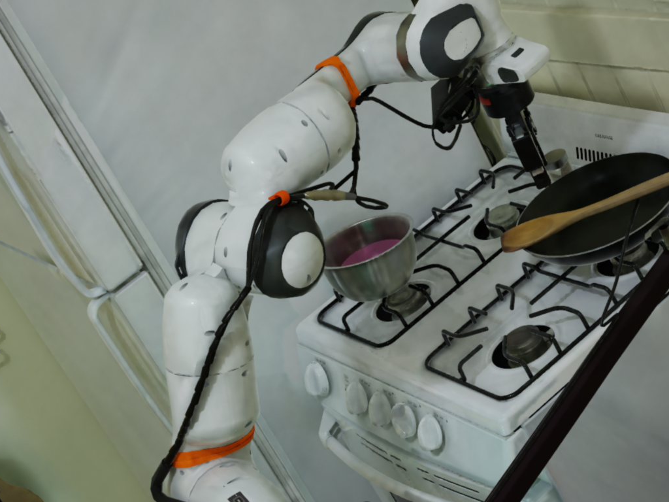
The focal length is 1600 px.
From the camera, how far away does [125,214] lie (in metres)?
2.58

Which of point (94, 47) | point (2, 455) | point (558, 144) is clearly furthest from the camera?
point (2, 455)

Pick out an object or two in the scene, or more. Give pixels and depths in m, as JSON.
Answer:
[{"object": "wooden spoon", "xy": [537, 227], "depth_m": 2.428}, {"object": "knob", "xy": [353, 398], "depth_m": 2.533}, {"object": "stove grate", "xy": [551, 274], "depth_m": 2.416}]

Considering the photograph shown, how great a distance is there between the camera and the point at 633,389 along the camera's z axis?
7.574 ft

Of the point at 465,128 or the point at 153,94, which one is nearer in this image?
the point at 153,94

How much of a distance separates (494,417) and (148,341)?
67.1 cm

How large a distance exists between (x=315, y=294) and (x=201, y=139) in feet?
1.17

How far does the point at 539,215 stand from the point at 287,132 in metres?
0.68

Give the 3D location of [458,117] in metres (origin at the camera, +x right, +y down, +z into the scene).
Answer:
(0.171, -0.183, 2.186)

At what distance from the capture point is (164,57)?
256.4 cm

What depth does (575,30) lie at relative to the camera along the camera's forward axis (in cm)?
255.0

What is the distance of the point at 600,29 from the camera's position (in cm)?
249.4

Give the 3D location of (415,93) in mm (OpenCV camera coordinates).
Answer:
(144, -279, 2824)

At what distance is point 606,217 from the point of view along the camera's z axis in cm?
245.8

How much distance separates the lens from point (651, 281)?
5.972 feet

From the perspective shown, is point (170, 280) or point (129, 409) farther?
point (129, 409)

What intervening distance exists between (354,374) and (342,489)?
1.298ft

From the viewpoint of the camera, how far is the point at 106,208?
254.7 cm
